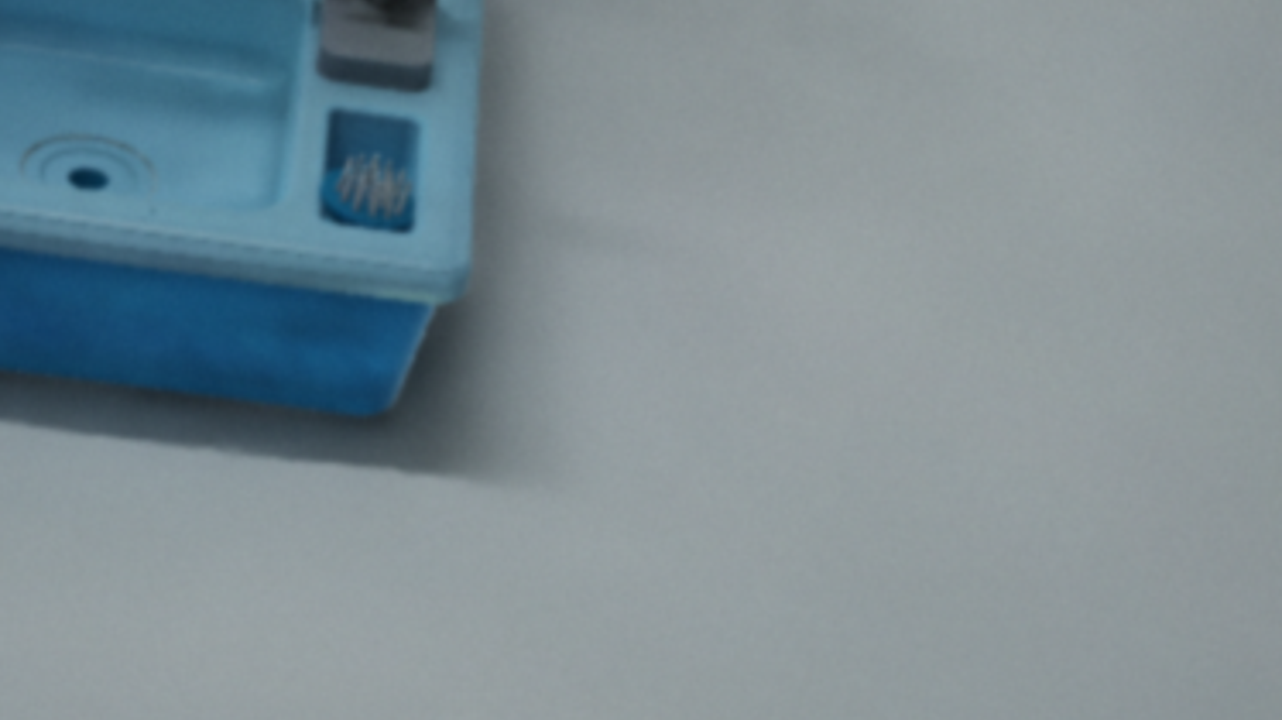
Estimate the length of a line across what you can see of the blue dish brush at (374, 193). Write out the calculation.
Actual size: about 3.9 cm
Edge pixels: (319, 193), (410, 193)
Size in the image = 410 - 319 = 91 px
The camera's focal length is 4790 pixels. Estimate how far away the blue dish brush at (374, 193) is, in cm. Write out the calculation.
Depth = focal length * actual size / size in the image = 4790 * 3.9 / 91 = 205.3 cm
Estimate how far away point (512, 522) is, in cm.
201.9
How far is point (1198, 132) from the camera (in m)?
2.387
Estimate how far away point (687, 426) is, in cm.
209.9
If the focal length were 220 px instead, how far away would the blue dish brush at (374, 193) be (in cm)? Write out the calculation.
Depth = focal length * actual size / size in the image = 220 * 3.9 / 91 = 9.4 cm
